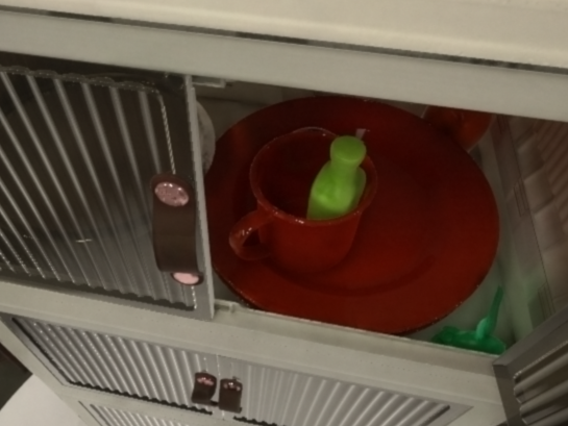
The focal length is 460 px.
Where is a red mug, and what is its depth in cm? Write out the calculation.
Location: (290, 181)
Edge pixels: (286, 267), (327, 133)
Size in pixels = sqrt((327 - 286)^2 + (267 - 133)^2) = 140 px
Physical size: about 11.0 cm
Distance from the camera = focal length * physical size / size in pixels = 460 * 11.0 / 140 = 36.1 cm
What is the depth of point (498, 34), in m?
0.123
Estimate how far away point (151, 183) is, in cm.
20.3
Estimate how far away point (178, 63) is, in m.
0.152
